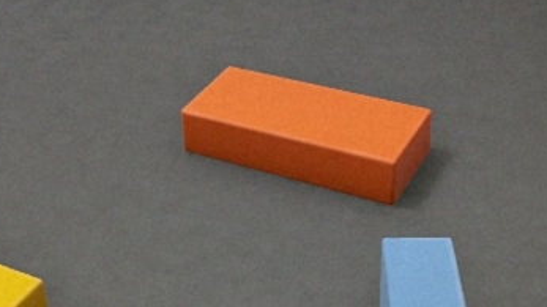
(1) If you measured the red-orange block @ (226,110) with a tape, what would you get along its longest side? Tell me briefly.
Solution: Maybe 67mm.
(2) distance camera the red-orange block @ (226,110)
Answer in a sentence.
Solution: The depth is 275mm.
